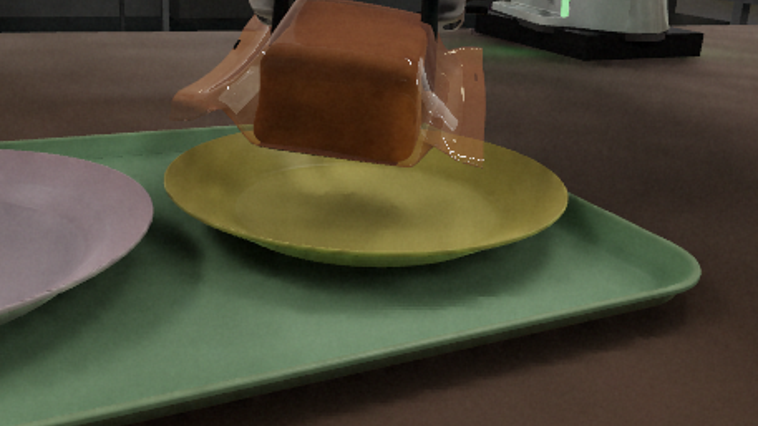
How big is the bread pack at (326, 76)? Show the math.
Real size ≈ 12.1 cm
Opposite edges: (220, 61), (485, 99)
Size in pixels = √((485 − 220)² + (99 − 61)²) = 268 px
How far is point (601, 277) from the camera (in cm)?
32.2
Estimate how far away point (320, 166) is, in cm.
43.1
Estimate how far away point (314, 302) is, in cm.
28.9
